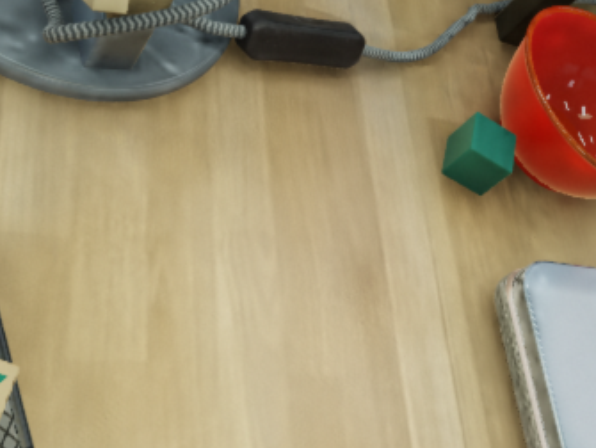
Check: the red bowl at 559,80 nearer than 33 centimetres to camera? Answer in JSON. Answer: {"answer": false}
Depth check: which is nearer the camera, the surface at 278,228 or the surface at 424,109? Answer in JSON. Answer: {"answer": "surface at 278,228"}
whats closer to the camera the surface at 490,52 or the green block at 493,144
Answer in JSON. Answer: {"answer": "green block at 493,144"}
